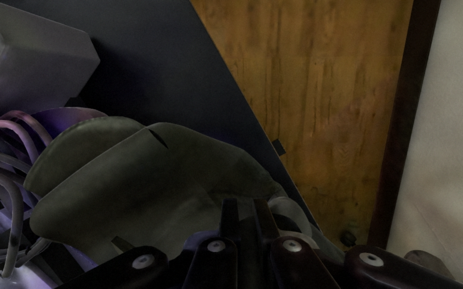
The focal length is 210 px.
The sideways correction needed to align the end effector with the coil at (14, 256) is 16.1 cm left.
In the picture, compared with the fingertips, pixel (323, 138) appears higher.
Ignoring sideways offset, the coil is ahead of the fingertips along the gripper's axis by 3.9 cm.
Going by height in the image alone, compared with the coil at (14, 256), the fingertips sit higher.
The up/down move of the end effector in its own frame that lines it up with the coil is 4.8 cm down.
